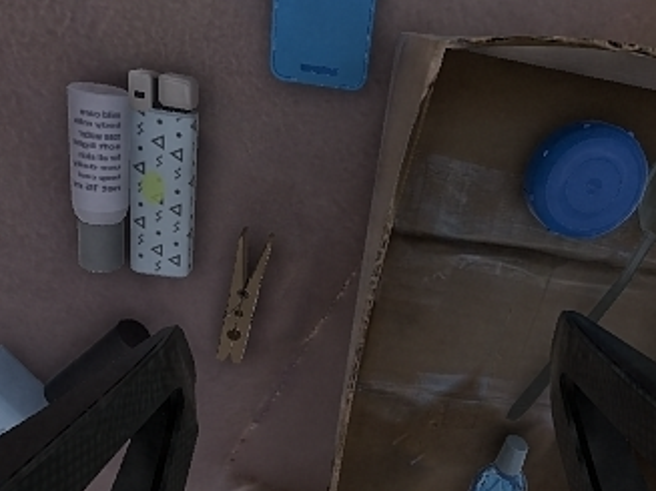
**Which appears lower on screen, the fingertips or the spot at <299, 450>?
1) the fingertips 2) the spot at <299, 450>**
2)

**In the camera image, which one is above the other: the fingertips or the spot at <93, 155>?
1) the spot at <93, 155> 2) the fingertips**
1)

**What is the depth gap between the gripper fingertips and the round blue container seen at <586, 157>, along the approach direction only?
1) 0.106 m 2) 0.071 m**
1)

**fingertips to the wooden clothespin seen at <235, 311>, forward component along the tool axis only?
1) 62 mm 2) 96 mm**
2)

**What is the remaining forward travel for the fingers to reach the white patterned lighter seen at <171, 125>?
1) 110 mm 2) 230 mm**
1)

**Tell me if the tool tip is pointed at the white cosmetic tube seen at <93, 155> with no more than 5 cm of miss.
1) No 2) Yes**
1)

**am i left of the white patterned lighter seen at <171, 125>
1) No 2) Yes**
1)

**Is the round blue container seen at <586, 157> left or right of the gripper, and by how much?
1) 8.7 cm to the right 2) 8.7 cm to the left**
1)

